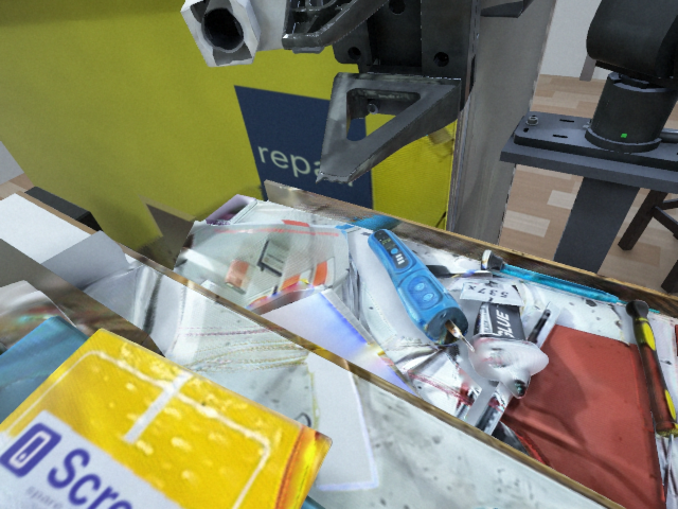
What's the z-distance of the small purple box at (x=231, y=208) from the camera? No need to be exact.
42cm.
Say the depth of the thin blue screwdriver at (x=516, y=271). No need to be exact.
32cm.
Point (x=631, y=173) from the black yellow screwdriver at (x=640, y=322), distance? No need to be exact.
18cm.
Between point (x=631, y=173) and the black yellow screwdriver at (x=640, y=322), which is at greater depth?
Point (x=631, y=173).
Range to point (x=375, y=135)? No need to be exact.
16cm.
